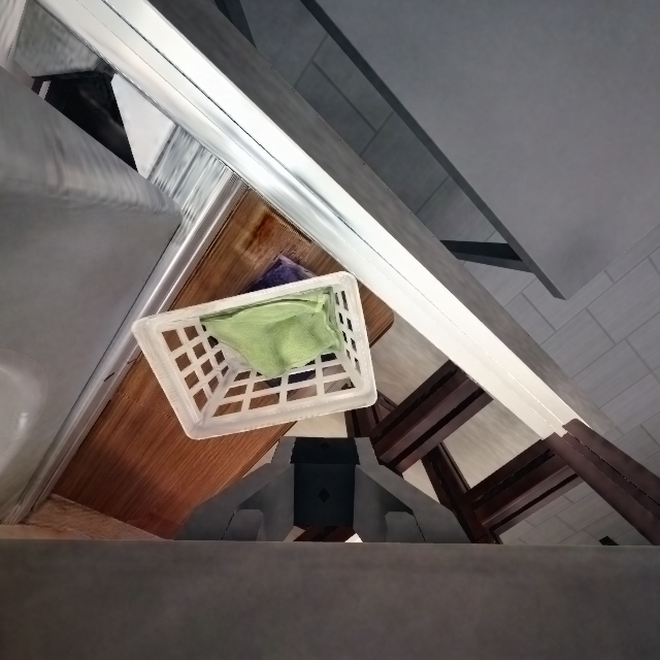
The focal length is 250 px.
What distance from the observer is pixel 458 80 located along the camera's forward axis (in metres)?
0.282

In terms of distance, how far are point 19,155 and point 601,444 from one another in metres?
0.402

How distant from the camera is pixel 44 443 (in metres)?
0.220

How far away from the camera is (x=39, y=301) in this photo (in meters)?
0.110

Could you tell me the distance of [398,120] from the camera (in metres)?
0.895

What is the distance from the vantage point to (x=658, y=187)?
0.328 meters

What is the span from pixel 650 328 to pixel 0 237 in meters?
2.037

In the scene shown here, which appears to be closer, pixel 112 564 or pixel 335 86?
pixel 112 564

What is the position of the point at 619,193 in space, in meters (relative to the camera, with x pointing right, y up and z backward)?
(0.381, 0.180, -0.329)

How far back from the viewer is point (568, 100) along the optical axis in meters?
0.292

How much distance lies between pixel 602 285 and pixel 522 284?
37.9cm

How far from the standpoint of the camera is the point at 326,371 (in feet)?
0.856

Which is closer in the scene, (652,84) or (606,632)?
(606,632)

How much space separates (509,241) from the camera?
361 mm

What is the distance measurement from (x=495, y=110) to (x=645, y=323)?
1.647 m

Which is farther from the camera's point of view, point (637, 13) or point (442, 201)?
point (442, 201)

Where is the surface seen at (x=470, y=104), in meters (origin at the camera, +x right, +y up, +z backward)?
(0.163, 0.261, -0.290)
